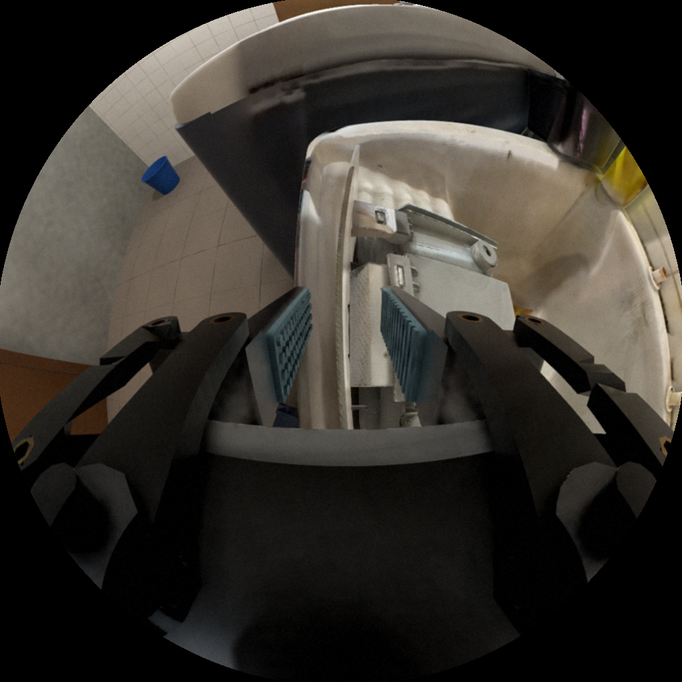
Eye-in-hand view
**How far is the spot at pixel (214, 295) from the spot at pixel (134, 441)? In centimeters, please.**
132.7

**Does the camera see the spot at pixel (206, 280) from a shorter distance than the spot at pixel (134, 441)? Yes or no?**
No.

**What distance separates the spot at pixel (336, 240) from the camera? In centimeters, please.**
20.4

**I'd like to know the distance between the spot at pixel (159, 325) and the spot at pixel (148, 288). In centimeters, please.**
180.5

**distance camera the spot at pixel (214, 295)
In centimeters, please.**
113.8

